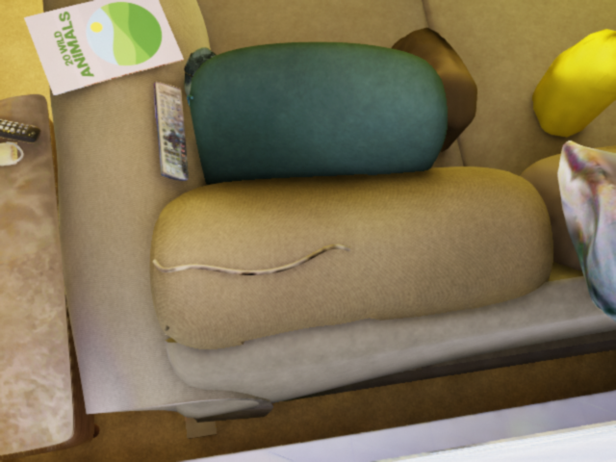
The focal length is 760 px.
**What's the distance to the magazine located at 126,45 from the camera position, in feet?**
The photo places the magazine located at 126,45 at a depth of 4.3 ft.

**Say the depth of the black remote control located at 22,129. Report lengths in feet.**
The black remote control located at 22,129 sits 4.5 ft from the camera.

**does the yellow pillow located at 558,91 sit further than 3 ft away from the lens**
Yes

